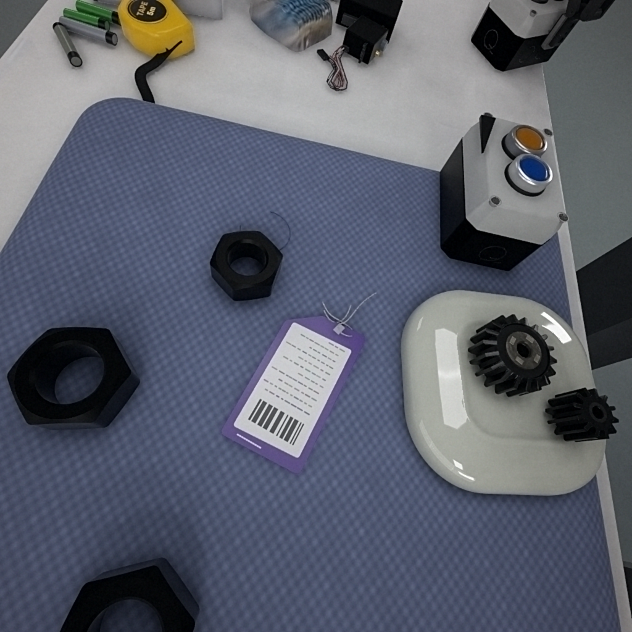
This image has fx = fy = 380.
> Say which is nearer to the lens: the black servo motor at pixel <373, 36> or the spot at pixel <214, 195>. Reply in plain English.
That would be the spot at pixel <214, 195>.
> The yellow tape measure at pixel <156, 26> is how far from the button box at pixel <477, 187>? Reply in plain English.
About 340 mm.
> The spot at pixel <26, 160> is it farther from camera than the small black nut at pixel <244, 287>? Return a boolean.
True
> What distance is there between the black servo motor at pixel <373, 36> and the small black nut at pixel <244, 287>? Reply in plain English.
I'd say 363 mm.
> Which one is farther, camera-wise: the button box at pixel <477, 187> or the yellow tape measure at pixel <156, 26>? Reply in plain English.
The yellow tape measure, by depth.
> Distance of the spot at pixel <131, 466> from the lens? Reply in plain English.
Close to 220 mm.
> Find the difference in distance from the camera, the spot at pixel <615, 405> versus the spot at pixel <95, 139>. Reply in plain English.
Looks like 861 mm.
